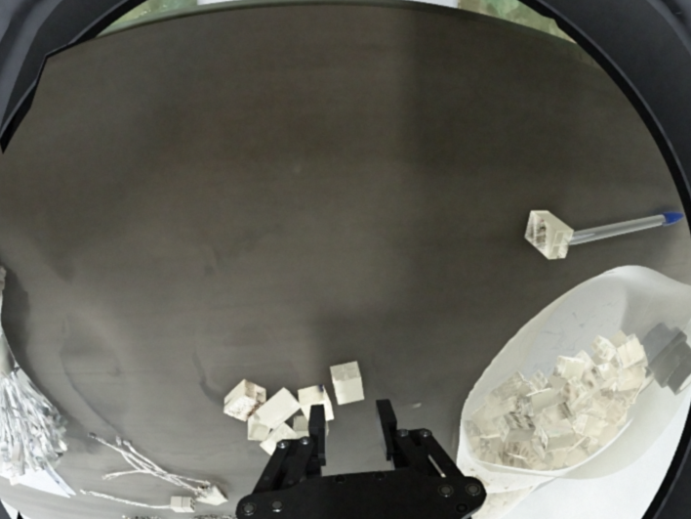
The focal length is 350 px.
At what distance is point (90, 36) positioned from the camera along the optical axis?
0.010m

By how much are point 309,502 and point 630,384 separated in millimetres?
302

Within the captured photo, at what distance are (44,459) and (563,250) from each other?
372mm

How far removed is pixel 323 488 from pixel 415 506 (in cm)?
3.4

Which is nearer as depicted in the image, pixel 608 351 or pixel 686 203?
pixel 686 203

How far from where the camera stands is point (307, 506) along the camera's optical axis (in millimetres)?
98

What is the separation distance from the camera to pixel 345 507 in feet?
0.319

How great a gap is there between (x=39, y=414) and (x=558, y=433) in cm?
38.3

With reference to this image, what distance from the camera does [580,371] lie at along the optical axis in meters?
0.245

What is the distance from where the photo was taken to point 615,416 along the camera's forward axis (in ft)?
0.771

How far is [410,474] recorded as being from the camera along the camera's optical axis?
11.1 centimetres

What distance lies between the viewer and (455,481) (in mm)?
105

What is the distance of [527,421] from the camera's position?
0.720 ft

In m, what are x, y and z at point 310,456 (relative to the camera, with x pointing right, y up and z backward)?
(-0.014, -0.083, -0.130)

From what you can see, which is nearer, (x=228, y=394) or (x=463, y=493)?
(x=463, y=493)

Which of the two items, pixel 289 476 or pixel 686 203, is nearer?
pixel 686 203

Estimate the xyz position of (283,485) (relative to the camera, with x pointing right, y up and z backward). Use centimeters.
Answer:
(-2.3, -8.6, -11.2)
